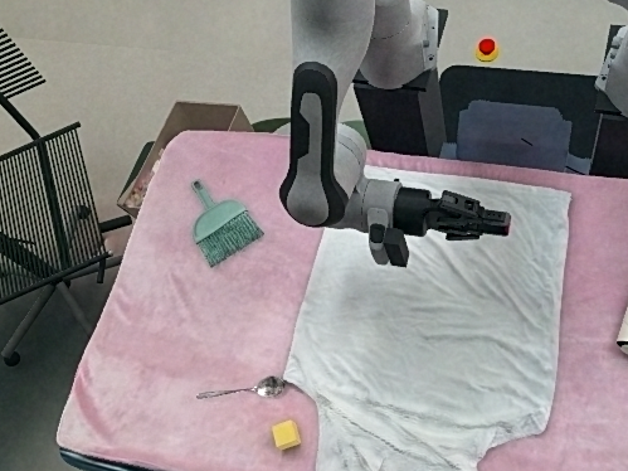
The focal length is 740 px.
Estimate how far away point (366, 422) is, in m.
1.237
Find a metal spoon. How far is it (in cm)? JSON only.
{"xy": [273, 384], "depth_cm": 129.9}
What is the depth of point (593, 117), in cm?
202.9
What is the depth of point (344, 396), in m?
1.260
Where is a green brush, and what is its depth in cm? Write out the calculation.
Location: (212, 238)
Edges: (192, 230), (240, 201)
Apparent size = √((240 - 192)² + (230 - 201)²) = 56 px
Real size ≈ 11.0 cm
Distance from the camera = focal length × real size / apparent size = 740 × 11.0 / 56 = 145.4 cm
